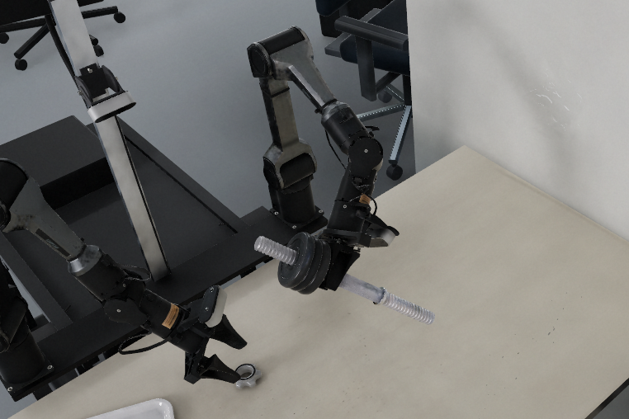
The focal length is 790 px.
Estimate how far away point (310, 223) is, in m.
1.687
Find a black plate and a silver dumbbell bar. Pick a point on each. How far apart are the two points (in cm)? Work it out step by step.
Black plate: pixel (292, 274), depth ≈ 124.9 cm
Silver dumbbell bar: pixel (379, 296), depth ≈ 133.9 cm
Offset across the image ≈ 13.9 cm
Depth offset = 133.9 - 124.9 = 9.0 cm
Distance = sqrt(offset across the image^2 + depth offset^2) = sqrt(13.9^2 + 9.0^2) = 16.6 cm
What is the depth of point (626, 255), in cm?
161.0
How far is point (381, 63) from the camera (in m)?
3.014
